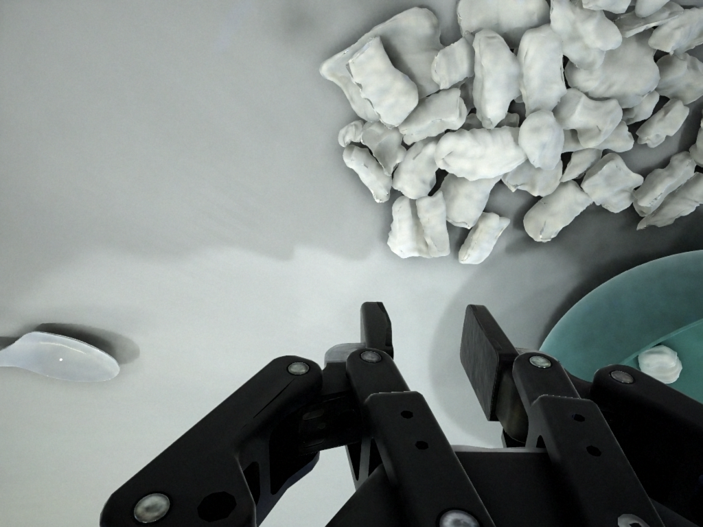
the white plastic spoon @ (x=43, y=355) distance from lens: 25.3cm
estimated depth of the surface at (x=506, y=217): 22.5cm
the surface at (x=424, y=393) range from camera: 28.3cm
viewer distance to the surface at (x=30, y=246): 22.3cm
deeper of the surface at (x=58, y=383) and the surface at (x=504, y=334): the surface at (x=58, y=383)
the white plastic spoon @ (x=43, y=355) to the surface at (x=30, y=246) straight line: 6.4cm
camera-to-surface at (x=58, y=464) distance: 30.4cm
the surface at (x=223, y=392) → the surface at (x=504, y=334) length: 18.2cm
